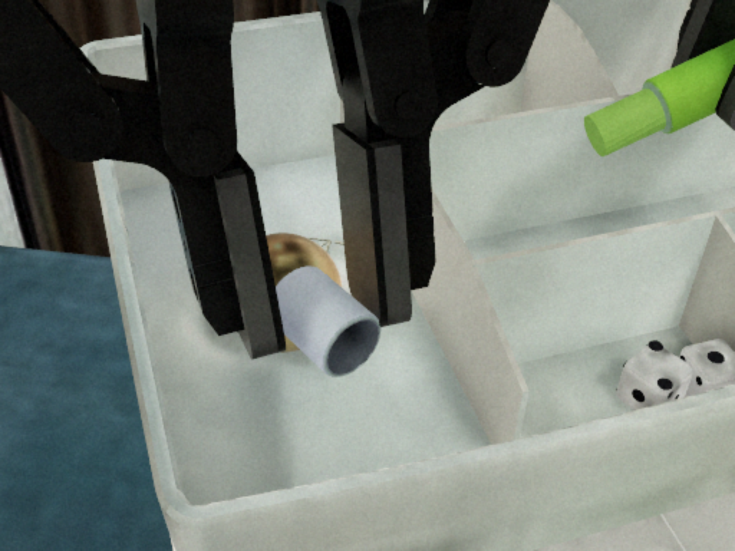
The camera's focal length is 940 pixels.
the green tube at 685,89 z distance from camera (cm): 23
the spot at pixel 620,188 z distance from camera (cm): 30
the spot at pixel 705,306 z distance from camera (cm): 25
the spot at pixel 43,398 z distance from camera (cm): 49
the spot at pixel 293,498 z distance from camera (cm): 19
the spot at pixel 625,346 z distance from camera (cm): 26
